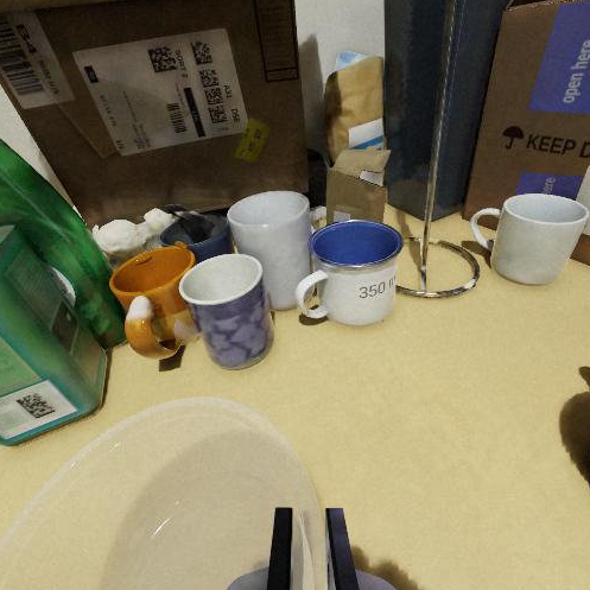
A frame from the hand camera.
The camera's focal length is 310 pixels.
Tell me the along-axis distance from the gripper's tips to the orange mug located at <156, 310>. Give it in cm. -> Approx. 18.1cm
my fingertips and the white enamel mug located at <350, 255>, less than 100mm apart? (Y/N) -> N
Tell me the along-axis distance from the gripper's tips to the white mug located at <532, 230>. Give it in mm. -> Approx. 204mm
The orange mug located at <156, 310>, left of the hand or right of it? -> Left
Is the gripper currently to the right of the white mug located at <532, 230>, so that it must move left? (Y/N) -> N
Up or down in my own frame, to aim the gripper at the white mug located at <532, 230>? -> Up
